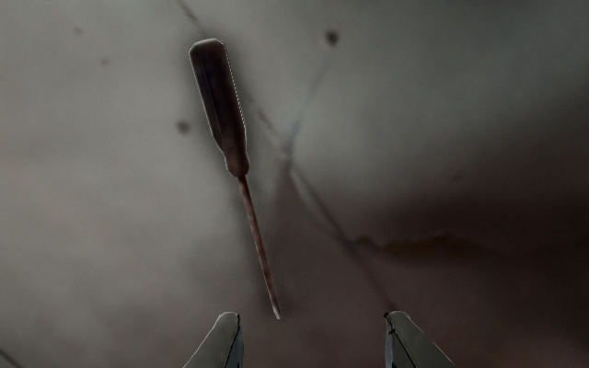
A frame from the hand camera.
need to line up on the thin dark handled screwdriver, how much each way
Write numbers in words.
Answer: Left thirty-six millimetres, up thirty-six millimetres.
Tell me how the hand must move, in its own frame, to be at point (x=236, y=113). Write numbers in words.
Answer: Left twenty-eight millimetres, up twenty-six millimetres, forward eighty-nine millimetres.
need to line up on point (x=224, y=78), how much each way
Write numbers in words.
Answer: Left thirty-one millimetres, up forty millimetres.
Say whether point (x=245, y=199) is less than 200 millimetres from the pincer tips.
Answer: Yes.
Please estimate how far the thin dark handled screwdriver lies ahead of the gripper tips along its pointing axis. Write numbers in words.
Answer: Eighty-six millimetres.
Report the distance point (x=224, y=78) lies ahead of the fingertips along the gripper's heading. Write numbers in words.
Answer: Eighty-nine millimetres.
